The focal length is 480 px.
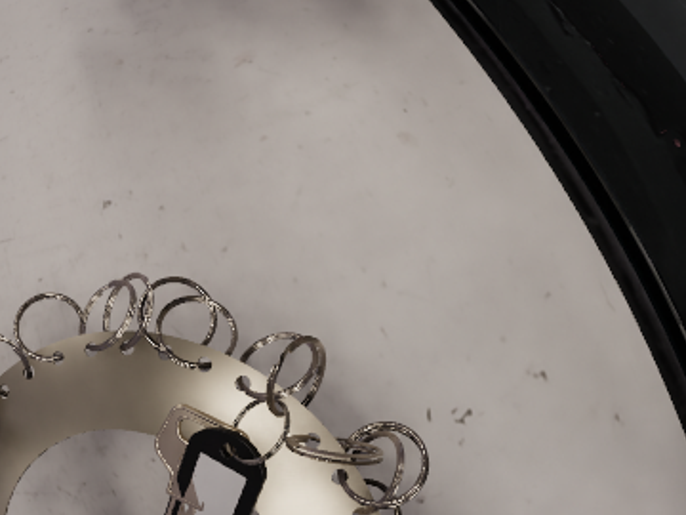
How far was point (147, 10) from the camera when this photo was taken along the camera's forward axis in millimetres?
260

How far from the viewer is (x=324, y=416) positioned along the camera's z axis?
19.9 cm

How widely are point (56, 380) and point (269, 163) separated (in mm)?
150

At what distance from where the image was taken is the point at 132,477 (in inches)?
7.28

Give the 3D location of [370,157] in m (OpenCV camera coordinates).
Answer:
(0.014, -0.050, 0.235)

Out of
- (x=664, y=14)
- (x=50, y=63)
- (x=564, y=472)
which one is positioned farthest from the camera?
(x=664, y=14)

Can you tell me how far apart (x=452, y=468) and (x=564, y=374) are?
0.070 meters

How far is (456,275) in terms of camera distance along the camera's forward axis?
0.220m

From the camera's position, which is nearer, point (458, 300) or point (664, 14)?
point (458, 300)

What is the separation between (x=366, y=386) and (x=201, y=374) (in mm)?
102

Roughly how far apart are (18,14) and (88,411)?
1.031 ft

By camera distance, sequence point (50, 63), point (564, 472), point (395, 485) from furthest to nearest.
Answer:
point (50, 63), point (564, 472), point (395, 485)

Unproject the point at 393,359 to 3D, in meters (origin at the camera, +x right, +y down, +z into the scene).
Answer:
(0.022, 0.045, 0.207)

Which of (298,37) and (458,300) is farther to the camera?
(298,37)

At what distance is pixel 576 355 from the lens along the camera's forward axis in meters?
0.211

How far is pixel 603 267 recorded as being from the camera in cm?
22.5

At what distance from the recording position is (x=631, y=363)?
0.692ft

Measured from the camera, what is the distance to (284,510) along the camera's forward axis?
106 mm

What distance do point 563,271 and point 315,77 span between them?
167 millimetres

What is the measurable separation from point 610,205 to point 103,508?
0.304m

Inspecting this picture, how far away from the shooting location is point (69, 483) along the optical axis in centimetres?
18.1

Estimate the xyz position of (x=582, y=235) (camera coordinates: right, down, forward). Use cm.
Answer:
(12.6, -1.1, 22.9)

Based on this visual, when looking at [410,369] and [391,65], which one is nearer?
[410,369]
